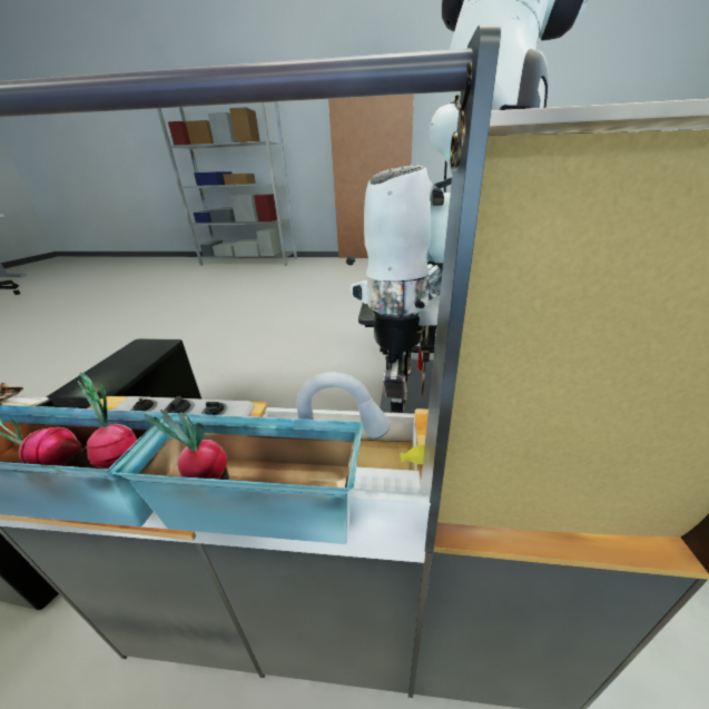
What's the camera depth reading for the red radish near (39, 447)? Answer in a sentence.
Its depth is about 39.8 centimeters.
Guess how far the tap near (364, 402) is from the lens. Answer in a sentence.
It's 41.0 centimeters away.
Depth estimate for the blue planter near (305, 498), please. Answer in a sentence.
It's 33.9 centimeters away.
What is the depth value of pixel (701, 195)? Answer in a sentence.
I'd estimate 22.5 centimeters.
Depth reading at pixel (610, 406)? Answer in a sentence.
I'd say 31.8 centimeters.
How much farther than pixel (547, 256) is pixel (661, 492) from the camera? Tell me briefly.
11.2 centimeters behind.
How much more distant than pixel (183, 437) is pixel (45, 671)? Answer in a sentence.
Pixel (45, 671) sits 42.7 centimeters further back.
